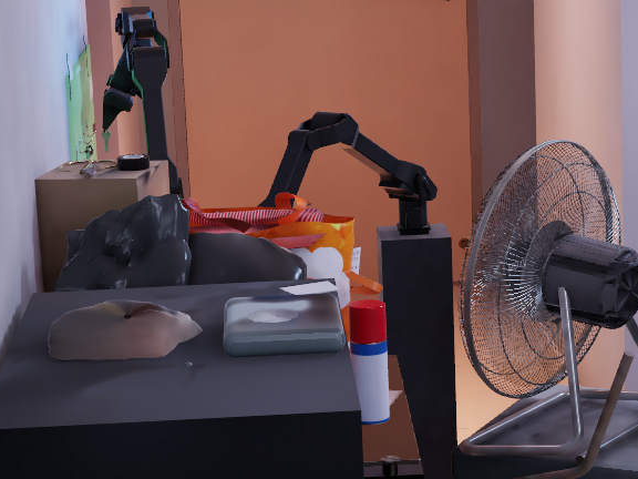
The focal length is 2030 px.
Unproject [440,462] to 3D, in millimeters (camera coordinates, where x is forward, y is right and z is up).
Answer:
(4132, 247, -454)

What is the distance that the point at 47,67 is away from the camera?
12.088 ft

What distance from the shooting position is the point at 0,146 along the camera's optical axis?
9.708 feet

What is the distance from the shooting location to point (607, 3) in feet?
15.296

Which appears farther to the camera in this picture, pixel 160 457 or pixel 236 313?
pixel 236 313

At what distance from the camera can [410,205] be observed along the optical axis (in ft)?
13.316

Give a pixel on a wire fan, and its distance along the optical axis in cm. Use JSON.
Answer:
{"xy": [531, 326], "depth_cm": 375.6}

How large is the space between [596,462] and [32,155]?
3.746 feet

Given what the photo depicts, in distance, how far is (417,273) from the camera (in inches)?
159.37

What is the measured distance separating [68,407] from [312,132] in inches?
54.56

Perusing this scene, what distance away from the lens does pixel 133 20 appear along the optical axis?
4.191 m

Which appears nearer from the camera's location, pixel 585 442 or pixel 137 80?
pixel 585 442

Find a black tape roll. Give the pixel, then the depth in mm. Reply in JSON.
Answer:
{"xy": [142, 159], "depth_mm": 3428}

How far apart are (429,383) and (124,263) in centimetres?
109.3

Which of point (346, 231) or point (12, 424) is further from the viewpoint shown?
point (346, 231)

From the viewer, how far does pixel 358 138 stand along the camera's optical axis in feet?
12.803

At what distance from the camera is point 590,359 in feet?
16.904

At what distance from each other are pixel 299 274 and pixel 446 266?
90.1 cm

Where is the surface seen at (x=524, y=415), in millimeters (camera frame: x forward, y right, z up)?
(3887, 393, -336)
